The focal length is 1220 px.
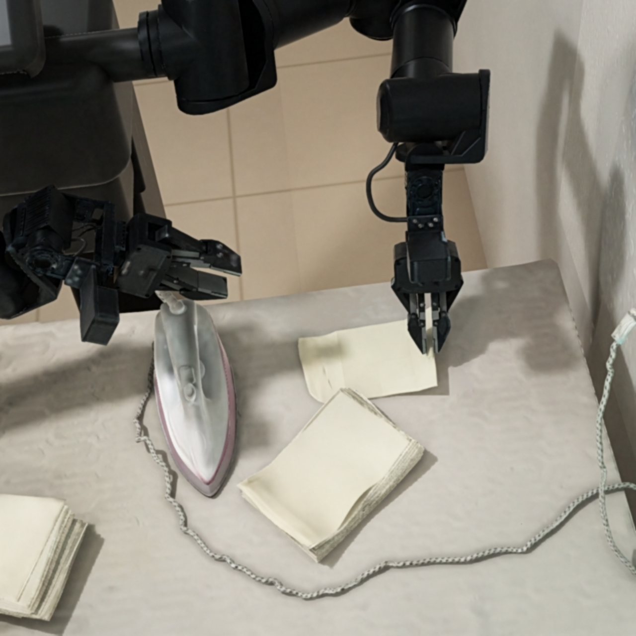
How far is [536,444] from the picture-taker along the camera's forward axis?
57.83 inches

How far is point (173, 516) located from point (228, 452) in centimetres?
10.1

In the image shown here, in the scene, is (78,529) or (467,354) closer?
(78,529)

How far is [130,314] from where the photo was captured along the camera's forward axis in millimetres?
1649

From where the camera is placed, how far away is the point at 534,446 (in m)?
1.467

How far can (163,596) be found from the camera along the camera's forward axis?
4.528 feet

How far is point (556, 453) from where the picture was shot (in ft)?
4.787

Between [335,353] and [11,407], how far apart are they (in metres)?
0.420

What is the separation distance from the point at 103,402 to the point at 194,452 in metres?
0.180

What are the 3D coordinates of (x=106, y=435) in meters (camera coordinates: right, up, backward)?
(-0.265, -0.147, -1.525)

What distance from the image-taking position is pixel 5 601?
1334 millimetres

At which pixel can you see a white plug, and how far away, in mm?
[630, 318], 1258 mm

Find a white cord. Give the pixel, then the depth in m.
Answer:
[607, 383], 1.285 m

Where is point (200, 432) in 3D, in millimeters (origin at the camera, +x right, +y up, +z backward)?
(-138, -135, -1437)

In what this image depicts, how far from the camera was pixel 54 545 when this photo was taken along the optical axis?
4.494ft

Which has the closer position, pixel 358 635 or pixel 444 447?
pixel 358 635

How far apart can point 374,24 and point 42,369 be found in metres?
0.622

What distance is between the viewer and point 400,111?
4.513 feet
